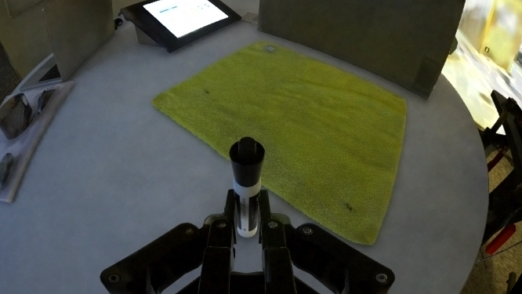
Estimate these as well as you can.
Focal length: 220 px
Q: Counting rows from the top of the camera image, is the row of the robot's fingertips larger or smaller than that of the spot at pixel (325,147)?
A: Larger.
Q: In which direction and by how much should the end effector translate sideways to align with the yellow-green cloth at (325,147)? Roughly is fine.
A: Right by 4 in.
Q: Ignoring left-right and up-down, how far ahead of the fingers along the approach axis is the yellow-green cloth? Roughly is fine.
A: 4 in.
